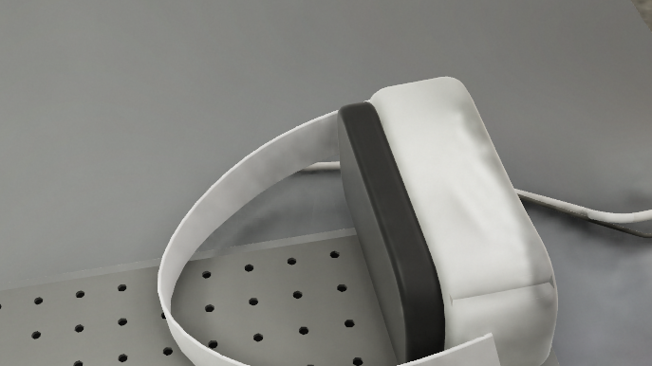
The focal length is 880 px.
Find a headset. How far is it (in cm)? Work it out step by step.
Pixel: (401, 200)
Edges: (181, 350), (520, 201)
Apparent size = √((520 - 181)² + (350 - 201)²) = 370 px
Real size ≈ 18.5 cm
Depth = focal length · real size / apparent size = 880 · 18.5 / 370 = 44.0 cm
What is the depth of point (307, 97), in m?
0.629
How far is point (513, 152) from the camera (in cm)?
56.7
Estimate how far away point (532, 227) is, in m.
0.413
